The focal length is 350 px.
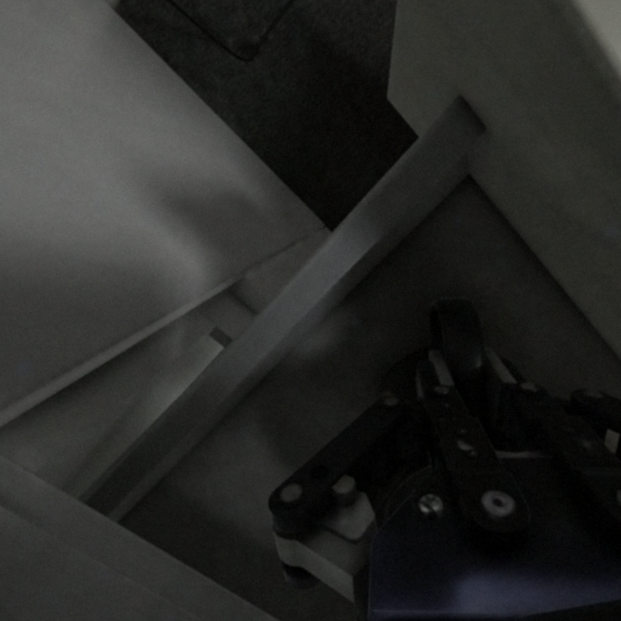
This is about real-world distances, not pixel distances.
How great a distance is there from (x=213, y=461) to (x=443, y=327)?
21.3 cm

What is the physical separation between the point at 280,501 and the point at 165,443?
0.429 feet

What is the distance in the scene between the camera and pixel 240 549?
0.297m

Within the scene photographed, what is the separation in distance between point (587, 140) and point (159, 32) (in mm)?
1006

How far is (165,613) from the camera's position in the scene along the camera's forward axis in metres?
0.107

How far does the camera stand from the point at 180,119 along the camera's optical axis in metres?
0.527

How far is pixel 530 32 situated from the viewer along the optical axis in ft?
0.225

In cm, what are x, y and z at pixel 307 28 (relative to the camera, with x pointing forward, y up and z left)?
(79.2, 56.3, -1.4)

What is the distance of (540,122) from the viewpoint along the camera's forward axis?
0.285ft

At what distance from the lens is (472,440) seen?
8.1 cm

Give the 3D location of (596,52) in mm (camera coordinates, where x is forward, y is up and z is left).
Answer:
(57, 43, -50)

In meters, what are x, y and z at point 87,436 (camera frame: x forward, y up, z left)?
(0.160, -0.057, 0.092)

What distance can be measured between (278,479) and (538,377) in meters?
0.205

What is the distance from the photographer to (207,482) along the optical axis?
27.9cm

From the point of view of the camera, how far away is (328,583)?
0.239ft

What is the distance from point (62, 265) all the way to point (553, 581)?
20.6 centimetres

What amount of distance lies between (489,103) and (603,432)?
10.9 cm

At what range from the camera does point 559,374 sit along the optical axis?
0.199m
